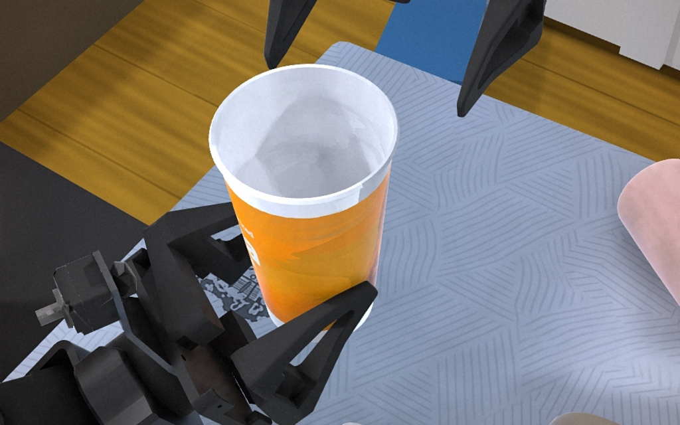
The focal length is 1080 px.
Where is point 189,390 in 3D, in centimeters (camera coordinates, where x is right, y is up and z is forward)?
(-7.3, -8.7, 52.3)

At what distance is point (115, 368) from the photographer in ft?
1.777

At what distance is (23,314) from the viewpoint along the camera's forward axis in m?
1.267

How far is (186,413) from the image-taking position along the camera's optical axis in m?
0.562

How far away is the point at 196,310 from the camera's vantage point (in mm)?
538

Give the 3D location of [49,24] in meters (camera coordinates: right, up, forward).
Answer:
(-0.487, 0.316, 1.805)

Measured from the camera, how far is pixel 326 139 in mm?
547

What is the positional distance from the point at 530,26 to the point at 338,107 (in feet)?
0.365

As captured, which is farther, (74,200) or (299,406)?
(74,200)

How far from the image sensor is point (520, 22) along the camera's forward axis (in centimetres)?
55.1

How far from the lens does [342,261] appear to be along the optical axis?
51.2 centimetres

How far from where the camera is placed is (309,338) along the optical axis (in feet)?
1.731

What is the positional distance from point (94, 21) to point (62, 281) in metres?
1.495

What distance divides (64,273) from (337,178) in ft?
0.500

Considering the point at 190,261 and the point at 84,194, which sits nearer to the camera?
the point at 190,261

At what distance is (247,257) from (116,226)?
0.777m
